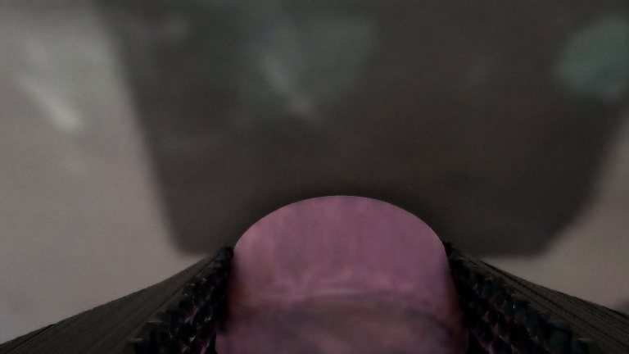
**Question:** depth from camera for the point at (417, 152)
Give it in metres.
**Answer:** 0.114 m

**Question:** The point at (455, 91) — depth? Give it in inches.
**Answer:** 4.1 in

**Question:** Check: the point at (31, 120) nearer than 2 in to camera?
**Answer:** no

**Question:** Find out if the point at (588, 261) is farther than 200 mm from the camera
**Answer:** no

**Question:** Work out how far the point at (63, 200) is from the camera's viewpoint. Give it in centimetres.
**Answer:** 12.4 cm

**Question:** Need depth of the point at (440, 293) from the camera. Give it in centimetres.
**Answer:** 9.6 cm

